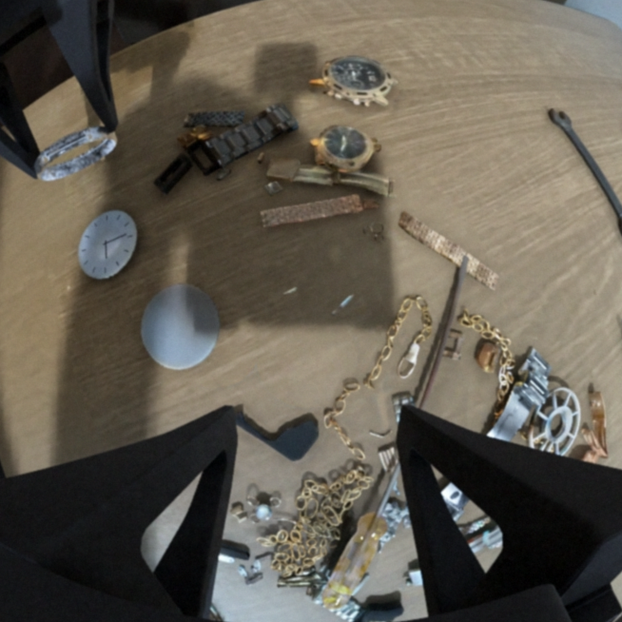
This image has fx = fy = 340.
distance between the silver watch band seen at x=521, y=398 and the spot at x=579, y=254 (cm): 11.3
distance between the long yellow handled screwdriver seen at x=334, y=589 and the dark open-end wrench seen at x=602, y=181 (cm): 33.5
distance between the silver watch case seen at x=76, y=145 and the large watch case seen at x=353, y=83 (cm): 16.8
distance between the spot at x=102, y=414 and the spot at x=607, y=302 (cm): 33.1
distance between the spot at x=555, y=48 and the spot at x=486, y=479 (cm): 44.6
distance between the spot at x=303, y=450 and the spot at x=81, y=338 (cm): 14.1
deeper of the silver watch case seen at x=76, y=145 and the dark open-end wrench seen at x=602, y=181: dark open-end wrench
depth of the large watch case seen at x=353, y=83 (cm): 18.3
